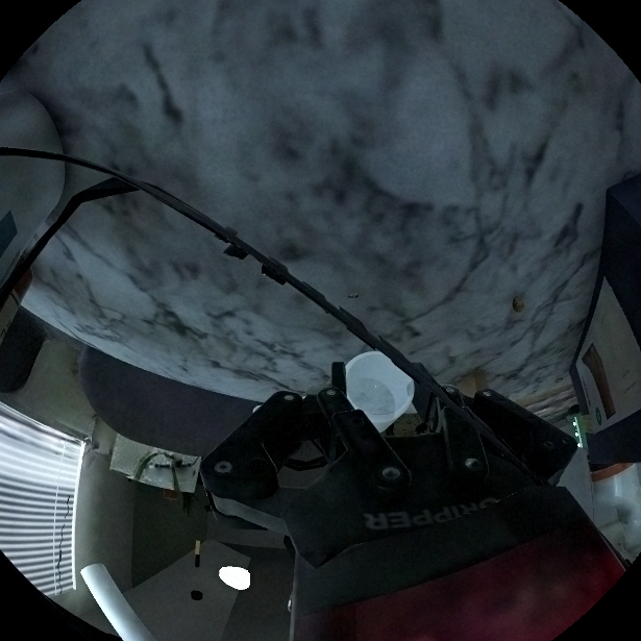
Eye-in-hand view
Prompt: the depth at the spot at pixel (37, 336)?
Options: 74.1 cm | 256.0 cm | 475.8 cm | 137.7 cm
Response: 74.1 cm

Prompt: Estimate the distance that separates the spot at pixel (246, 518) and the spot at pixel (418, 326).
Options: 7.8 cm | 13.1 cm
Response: 13.1 cm

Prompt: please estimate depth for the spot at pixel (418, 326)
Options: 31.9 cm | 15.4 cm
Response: 15.4 cm

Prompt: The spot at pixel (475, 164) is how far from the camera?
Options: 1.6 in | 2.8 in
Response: 2.8 in

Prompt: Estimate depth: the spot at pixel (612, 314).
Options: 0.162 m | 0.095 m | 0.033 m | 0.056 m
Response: 0.095 m

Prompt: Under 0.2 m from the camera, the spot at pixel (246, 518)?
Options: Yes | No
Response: Yes

